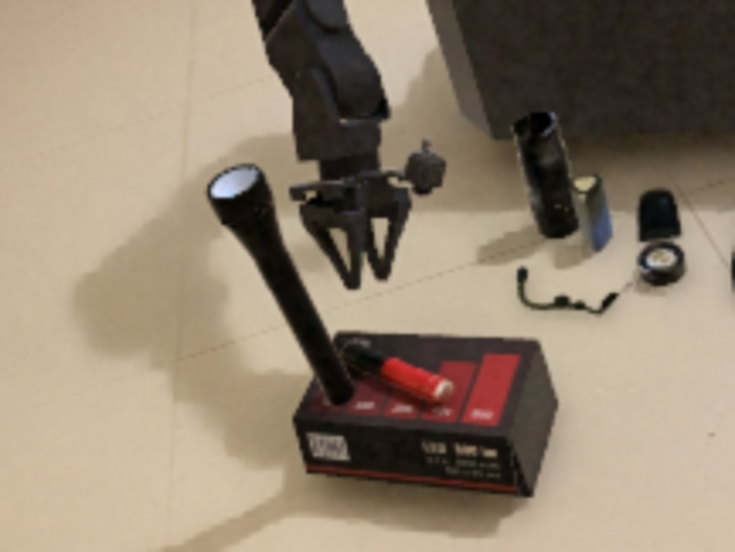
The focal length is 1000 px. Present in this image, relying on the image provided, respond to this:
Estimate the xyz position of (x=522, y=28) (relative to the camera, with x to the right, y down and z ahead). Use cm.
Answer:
(17.2, -27.2, 109.3)

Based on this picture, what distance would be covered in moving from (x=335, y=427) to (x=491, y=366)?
0.490 ft

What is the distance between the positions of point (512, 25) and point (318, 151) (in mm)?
338

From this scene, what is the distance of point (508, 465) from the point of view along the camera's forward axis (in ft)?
2.73

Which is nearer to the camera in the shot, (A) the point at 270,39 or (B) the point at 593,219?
(A) the point at 270,39

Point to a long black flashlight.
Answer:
[250, 209]

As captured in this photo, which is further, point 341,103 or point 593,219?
point 593,219

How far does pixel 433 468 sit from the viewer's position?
34.28 inches

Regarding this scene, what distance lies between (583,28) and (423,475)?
51.2 centimetres

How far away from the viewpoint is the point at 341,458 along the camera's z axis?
91.3 centimetres

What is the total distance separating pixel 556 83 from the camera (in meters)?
1.13

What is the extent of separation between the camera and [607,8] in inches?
40.89

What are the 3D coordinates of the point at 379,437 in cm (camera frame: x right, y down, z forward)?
(1.2, 14.1, 88.2)

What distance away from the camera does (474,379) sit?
0.88 m

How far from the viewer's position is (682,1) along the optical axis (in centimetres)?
100.3

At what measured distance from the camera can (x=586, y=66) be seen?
1.10 meters

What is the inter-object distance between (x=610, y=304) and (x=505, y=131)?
11.45 inches
